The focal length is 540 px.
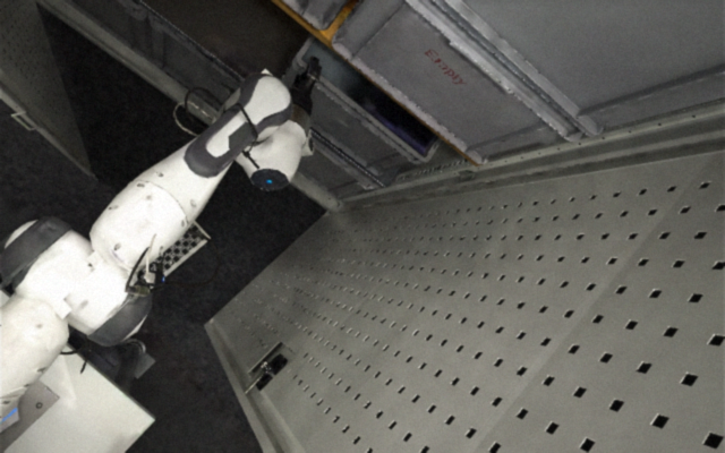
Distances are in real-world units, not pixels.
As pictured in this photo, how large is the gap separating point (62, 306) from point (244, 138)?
14.09 inches

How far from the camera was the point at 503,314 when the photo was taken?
0.616m

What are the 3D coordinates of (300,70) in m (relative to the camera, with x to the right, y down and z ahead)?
(-0.142, -0.359, 1.246)

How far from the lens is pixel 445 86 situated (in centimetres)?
93.5

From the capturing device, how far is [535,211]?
2.558ft

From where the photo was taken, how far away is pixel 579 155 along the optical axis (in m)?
0.870

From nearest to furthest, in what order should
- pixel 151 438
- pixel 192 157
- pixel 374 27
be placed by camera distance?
1. pixel 192 157
2. pixel 374 27
3. pixel 151 438

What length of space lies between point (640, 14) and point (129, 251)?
27.57 inches

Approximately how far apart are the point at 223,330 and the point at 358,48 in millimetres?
975

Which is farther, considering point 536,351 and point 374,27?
point 374,27

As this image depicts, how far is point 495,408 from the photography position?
0.497 meters

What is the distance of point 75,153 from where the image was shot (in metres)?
1.568

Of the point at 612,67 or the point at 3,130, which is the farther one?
the point at 3,130

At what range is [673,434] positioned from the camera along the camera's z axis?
14.01 inches

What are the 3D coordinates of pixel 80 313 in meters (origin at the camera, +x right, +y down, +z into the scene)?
(-0.394, 0.121, 0.755)

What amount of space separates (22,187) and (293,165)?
1.242m

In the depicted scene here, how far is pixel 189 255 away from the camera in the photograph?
1942 mm
